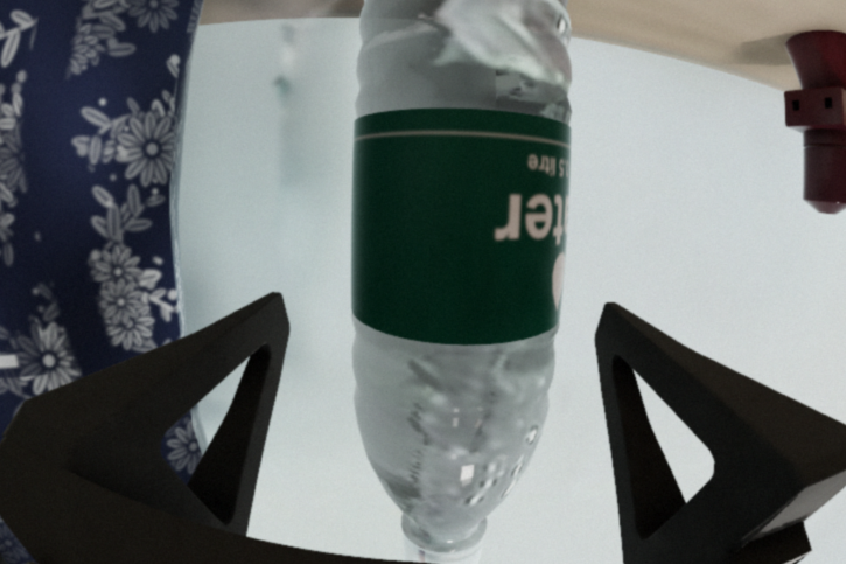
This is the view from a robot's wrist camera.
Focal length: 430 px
Operator: In this image, is the clear water bottle near x=482, y=57 less than 0.13 m from the tips of the fingers? (yes/no)
Robot: Yes.
Operator: Is the gap between the fingertips and the spot at pixel x=567, y=134 smaller than 0.08 m? (yes/no)
Robot: Yes.
